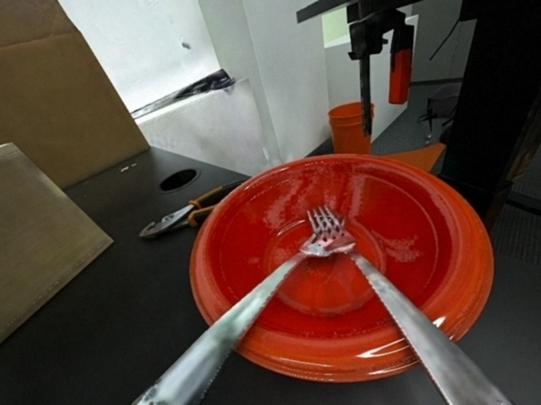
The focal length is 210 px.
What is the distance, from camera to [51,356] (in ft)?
0.538

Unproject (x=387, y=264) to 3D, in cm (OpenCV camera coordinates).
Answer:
(8.3, 4.4, 15.3)

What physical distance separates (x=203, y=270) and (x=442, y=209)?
0.474 feet

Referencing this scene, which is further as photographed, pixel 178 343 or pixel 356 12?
pixel 356 12

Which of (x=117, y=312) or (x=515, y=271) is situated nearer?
(x=515, y=271)

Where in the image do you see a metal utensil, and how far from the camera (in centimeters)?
(177,380), 6.8 centimeters

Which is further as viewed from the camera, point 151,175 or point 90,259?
point 151,175

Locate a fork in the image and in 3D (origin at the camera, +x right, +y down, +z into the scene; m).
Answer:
(455, 374), at (0.054, 0.050, 0.063)

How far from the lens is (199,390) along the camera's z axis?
66mm

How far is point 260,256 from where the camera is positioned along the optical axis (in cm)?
18.5

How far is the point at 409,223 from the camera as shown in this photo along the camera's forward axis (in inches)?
5.79

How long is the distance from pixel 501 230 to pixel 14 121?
163.9cm

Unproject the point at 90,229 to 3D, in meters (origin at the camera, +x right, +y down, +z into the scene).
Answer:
(-0.215, 0.032, 0.246)

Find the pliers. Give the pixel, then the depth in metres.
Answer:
(201, 211), 0.247 metres

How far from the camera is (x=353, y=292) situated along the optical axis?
0.146m

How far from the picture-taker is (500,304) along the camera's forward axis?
12.4 cm

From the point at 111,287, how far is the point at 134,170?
1.163ft

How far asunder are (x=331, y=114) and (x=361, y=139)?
313 mm

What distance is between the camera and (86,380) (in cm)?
14.4

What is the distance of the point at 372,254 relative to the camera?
165mm
